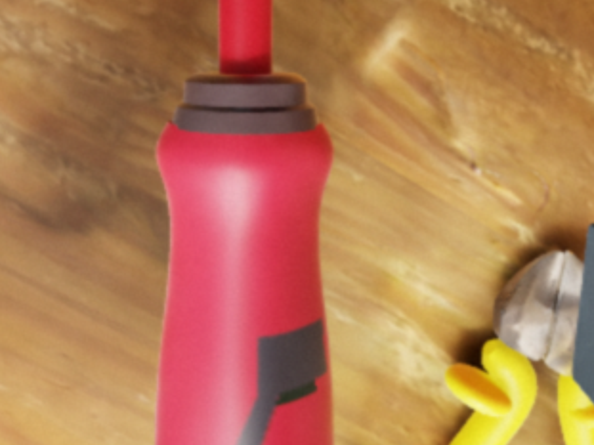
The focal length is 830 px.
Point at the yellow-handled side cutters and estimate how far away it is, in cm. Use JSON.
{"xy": [507, 396], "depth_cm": 27.7}
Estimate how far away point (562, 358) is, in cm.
27.6
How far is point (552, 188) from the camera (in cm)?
27.7
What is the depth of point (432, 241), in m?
0.280
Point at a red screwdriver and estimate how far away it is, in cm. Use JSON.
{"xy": [216, 174], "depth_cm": 11.3}
